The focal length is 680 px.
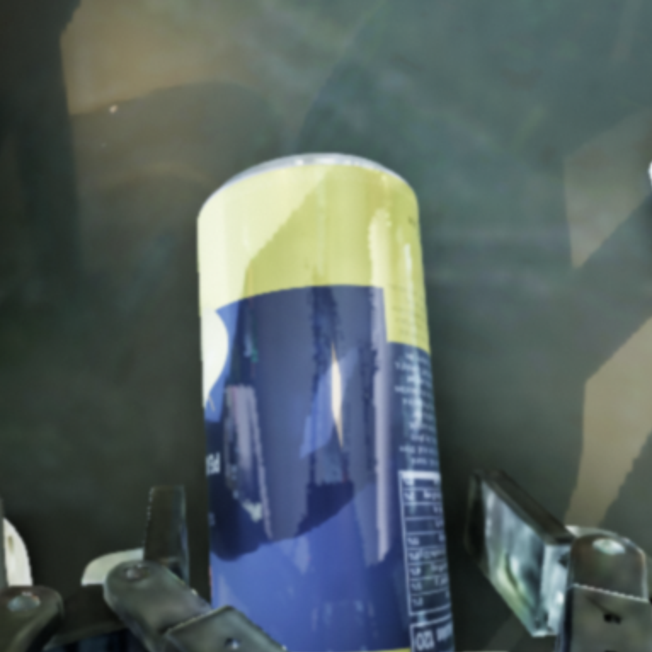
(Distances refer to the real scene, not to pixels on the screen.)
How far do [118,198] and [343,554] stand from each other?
0.144 meters

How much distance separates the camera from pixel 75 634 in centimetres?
10.0

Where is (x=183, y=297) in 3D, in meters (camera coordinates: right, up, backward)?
(-0.046, 0.008, -0.213)

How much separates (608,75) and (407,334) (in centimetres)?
11.6

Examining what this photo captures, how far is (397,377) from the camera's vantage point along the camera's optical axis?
15.2cm

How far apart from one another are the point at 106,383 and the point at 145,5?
130mm

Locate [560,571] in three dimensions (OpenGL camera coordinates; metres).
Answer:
(0.044, -0.047, -0.130)

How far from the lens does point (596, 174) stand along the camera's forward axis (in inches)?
8.53

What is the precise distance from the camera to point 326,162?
160 mm

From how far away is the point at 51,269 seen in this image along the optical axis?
218 millimetres

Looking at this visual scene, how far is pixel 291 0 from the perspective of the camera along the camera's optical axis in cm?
24.0

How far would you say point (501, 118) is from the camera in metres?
0.223

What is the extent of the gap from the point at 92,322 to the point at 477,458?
0.125 metres

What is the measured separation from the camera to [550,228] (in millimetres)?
213

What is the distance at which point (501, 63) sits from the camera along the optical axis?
0.749 feet

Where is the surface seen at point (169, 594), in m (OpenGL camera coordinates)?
(-0.026, -0.044, -0.103)
